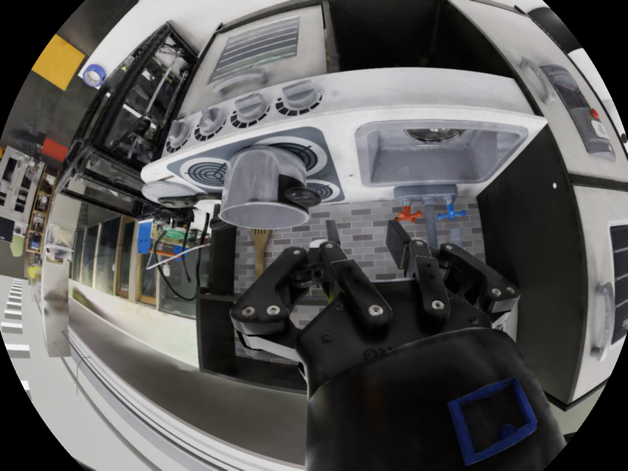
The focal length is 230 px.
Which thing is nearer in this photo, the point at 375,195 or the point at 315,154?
the point at 315,154

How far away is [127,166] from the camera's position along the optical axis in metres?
0.341

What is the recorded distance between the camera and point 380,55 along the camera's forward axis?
0.491 meters

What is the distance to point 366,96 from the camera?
0.234 m

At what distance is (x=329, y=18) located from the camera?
11.68 inches

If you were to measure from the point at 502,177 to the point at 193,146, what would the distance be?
1.675ft

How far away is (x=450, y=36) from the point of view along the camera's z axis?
0.314 meters

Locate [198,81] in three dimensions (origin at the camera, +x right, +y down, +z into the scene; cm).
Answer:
(-23.7, -31.8, 34.8)

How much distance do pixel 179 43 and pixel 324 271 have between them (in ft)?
2.605

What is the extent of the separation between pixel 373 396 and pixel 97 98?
3.458 feet

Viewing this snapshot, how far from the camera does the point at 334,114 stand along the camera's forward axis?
220mm

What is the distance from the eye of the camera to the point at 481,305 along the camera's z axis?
85 mm

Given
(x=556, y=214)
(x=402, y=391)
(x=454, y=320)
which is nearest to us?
(x=402, y=391)

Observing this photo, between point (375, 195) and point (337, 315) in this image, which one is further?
point (375, 195)

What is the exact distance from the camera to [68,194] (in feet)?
1.320

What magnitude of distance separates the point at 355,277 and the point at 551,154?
1.056 feet

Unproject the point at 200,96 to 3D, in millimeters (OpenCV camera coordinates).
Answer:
(-212, -260, 329)
